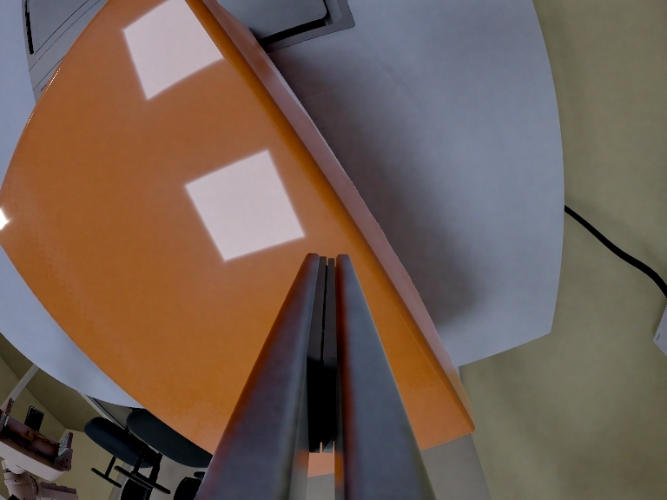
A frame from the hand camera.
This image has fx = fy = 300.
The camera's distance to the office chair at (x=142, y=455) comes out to 1.10 m.
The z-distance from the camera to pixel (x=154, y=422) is 0.93 m.
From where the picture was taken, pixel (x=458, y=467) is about 1.24 m away.
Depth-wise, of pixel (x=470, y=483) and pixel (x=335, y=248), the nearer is pixel (x=335, y=248).
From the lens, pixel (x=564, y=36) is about 0.19 m away.
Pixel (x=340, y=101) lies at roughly 0.25 m from the camera.
